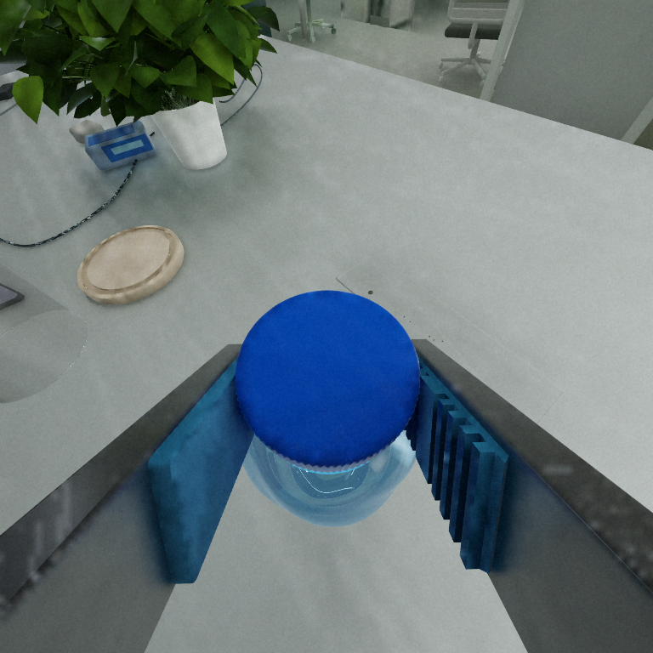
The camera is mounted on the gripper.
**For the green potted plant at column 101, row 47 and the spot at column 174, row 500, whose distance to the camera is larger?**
the green potted plant at column 101, row 47

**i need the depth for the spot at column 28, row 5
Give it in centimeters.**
34.1 cm

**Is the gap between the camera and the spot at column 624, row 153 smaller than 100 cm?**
yes

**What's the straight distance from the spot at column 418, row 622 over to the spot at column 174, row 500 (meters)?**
0.298 m

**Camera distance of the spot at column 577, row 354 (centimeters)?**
32.9 cm

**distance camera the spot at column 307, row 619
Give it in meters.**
0.230 m

